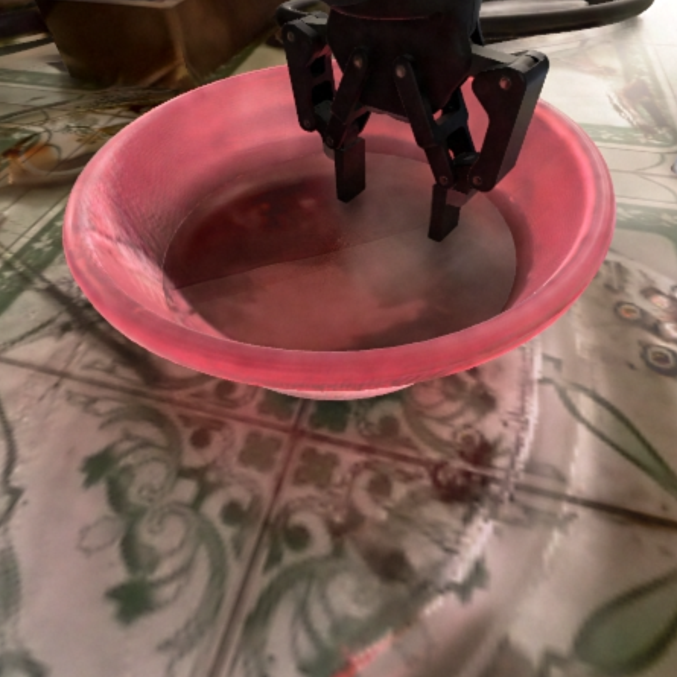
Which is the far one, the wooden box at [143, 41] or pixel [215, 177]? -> The wooden box at [143, 41].
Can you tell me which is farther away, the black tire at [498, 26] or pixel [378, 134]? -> The black tire at [498, 26].
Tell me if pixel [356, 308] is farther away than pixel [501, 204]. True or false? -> False.
